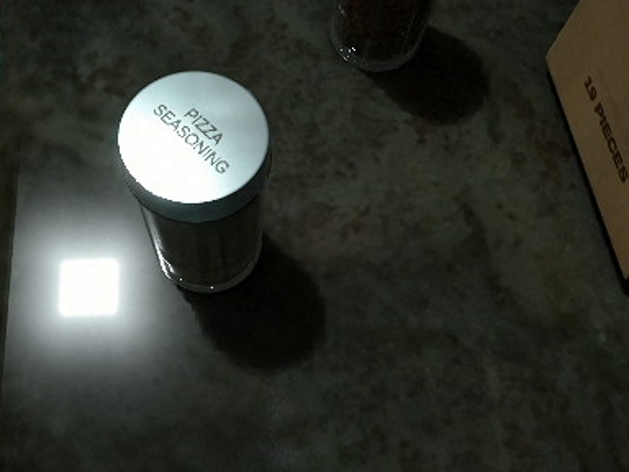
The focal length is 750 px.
Prompt: I'm wondering how far the point at (x=94, y=454) is from the point at (x=572, y=358). I need it in centimeters. Round it. Just the number.
Response: 18

Prompt: Which has the larger distance to the camera, the point at (x=94, y=454) or the point at (x=339, y=220)?
Response: point at (x=339, y=220)

Prompt: What is the distance between the camera and the point at (x=164, y=420) in centimeters? Round it. Just the number.
Response: 27

Prompt: does the point at (x=330, y=451) sit further than 40 centimetres away from the lens
Response: no

